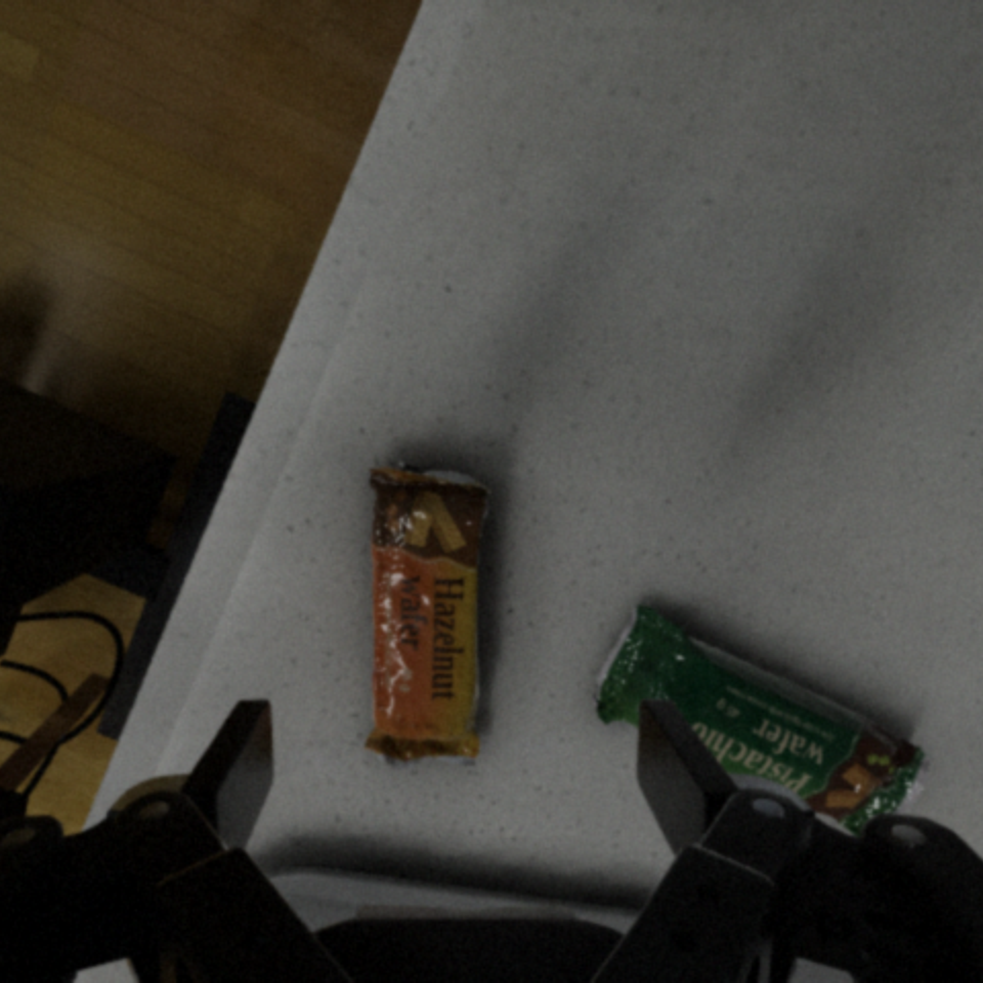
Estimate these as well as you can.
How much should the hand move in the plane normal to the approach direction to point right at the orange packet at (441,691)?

Left: 0.003 metres / down: 0.034 metres.

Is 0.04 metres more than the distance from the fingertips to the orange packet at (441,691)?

No.

